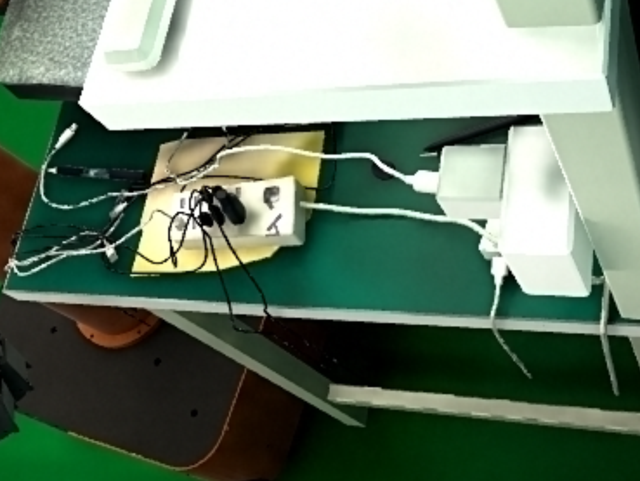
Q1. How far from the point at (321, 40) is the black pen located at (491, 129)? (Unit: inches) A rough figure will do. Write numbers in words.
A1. seventeen inches

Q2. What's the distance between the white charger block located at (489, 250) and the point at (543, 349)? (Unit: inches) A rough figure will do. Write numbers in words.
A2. thirty-one inches

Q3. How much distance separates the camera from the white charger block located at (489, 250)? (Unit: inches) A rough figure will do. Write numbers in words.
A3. twenty-nine inches

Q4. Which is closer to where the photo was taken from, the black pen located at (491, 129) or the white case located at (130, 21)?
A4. the white case

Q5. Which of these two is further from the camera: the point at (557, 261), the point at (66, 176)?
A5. the point at (66, 176)

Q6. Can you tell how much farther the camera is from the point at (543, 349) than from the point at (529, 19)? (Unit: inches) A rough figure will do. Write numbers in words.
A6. forty-five inches

